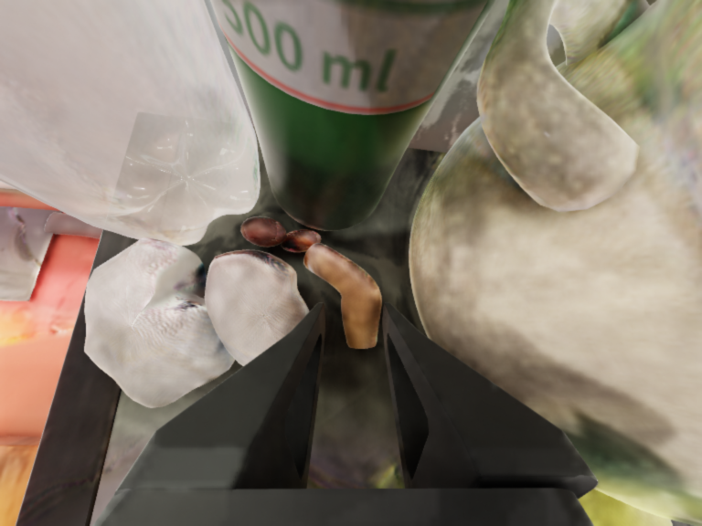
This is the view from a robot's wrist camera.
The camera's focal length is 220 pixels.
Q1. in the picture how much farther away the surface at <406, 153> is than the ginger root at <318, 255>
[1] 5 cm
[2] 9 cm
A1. 1

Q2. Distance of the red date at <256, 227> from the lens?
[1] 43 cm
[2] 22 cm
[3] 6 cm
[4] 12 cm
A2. 4

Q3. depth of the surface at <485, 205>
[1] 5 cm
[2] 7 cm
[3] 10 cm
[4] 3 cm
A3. 2

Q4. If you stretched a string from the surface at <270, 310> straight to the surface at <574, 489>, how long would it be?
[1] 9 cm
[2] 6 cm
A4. 1

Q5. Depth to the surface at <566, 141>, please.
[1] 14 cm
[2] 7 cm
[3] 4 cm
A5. 3

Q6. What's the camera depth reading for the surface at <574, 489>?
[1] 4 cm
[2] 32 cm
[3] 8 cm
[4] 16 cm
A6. 1

